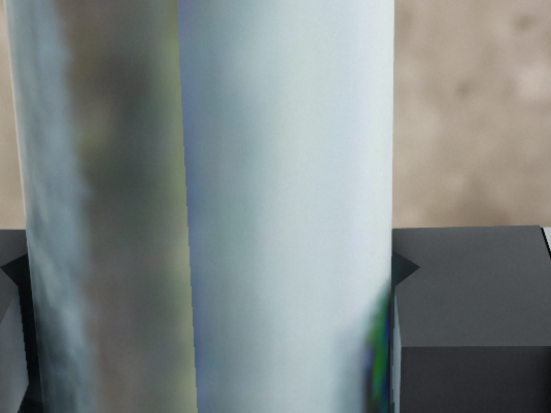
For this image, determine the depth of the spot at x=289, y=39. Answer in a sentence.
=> The spot at x=289, y=39 sits about 6.5 centimetres away.
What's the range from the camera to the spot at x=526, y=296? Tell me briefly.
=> Approximately 7.4 centimetres.
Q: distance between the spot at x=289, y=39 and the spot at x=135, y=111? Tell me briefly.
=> Just about 0.8 centimetres.
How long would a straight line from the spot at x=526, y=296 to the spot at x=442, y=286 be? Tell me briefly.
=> 0.5 centimetres or so.
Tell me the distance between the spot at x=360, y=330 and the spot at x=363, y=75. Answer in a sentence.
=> My estimate is 1.5 centimetres.
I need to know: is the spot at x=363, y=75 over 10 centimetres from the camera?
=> No
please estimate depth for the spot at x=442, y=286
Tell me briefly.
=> 7.6 centimetres.
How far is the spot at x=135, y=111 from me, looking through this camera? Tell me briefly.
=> Approximately 6.5 centimetres.
